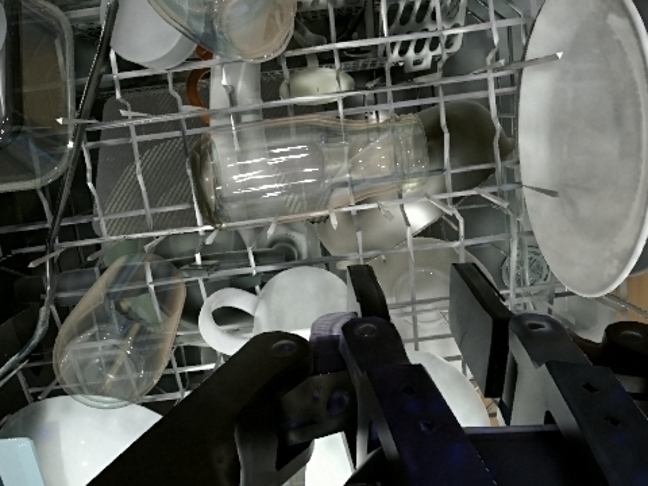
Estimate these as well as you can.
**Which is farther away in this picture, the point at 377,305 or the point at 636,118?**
The point at 636,118, by depth.

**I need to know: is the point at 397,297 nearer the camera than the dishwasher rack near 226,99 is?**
no

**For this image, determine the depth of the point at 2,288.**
About 47.5 cm.

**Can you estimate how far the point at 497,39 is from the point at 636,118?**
Looks like 15.8 cm.

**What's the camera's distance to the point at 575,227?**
The depth is 40.2 cm.

